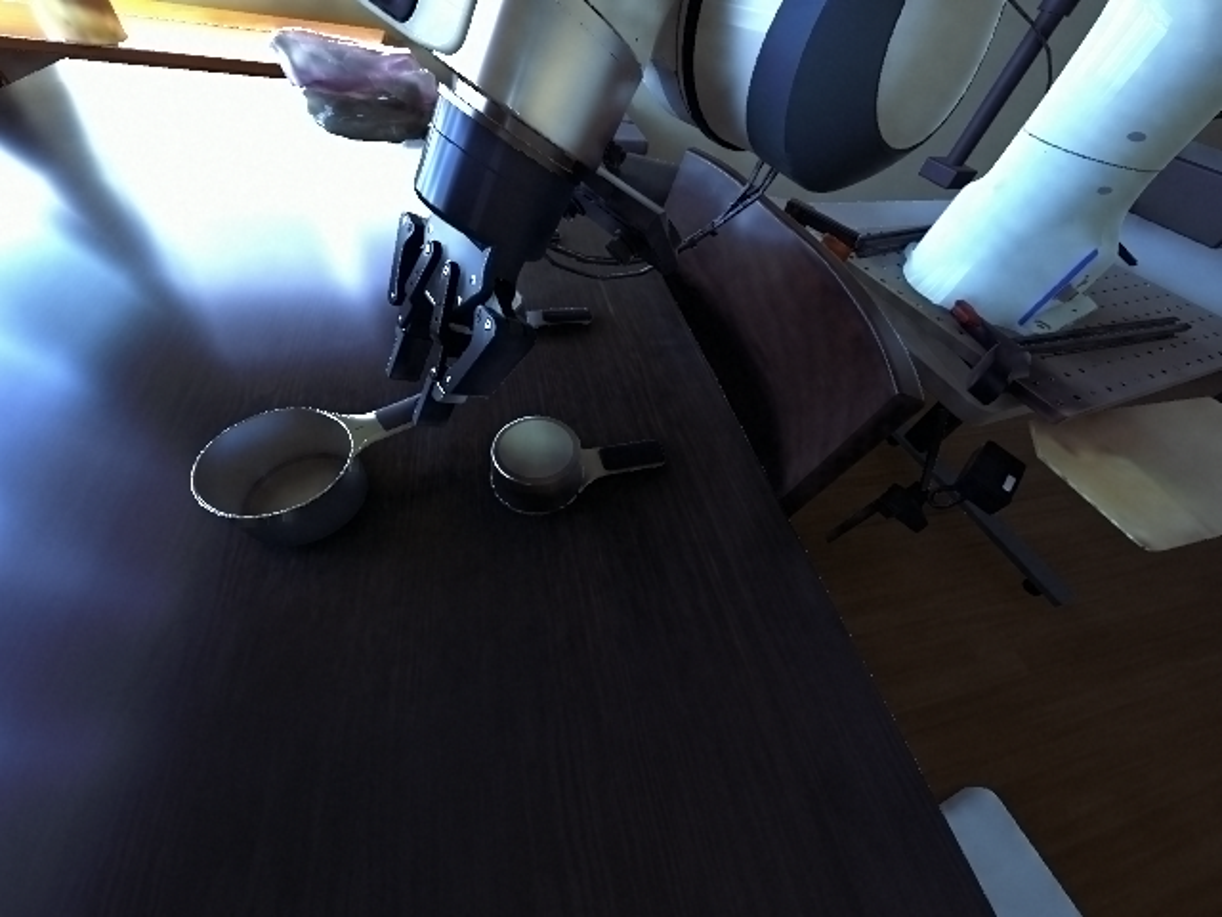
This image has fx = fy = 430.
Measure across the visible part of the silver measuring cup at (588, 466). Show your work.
Physical size: about 12.6 cm
Opposite edges: (491, 466), (651, 466)
Size in the image = 651 - 491 = 160 px
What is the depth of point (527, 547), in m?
0.303
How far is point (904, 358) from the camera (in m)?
0.306
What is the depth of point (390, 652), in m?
0.252
